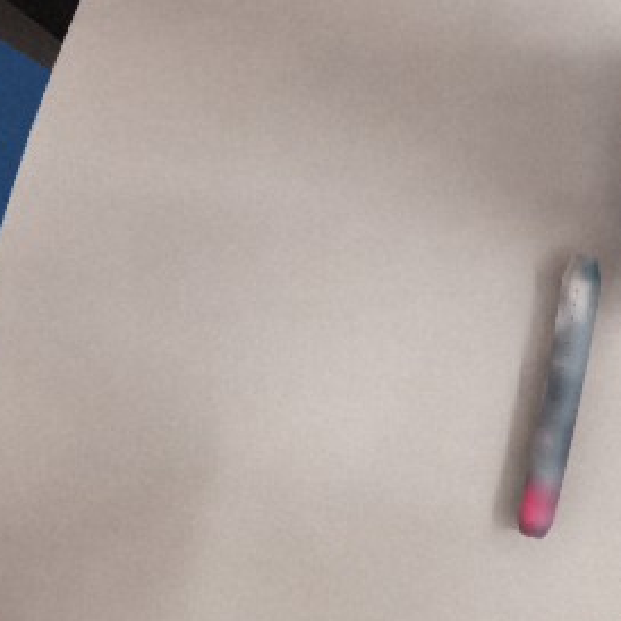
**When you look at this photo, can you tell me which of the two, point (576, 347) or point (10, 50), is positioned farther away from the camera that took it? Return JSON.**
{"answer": "point (10, 50)"}

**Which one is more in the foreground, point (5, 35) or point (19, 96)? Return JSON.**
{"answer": "point (5, 35)"}

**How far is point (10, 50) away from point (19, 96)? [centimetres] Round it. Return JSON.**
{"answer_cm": 7}

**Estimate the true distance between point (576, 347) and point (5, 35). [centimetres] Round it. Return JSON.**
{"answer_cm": 28}

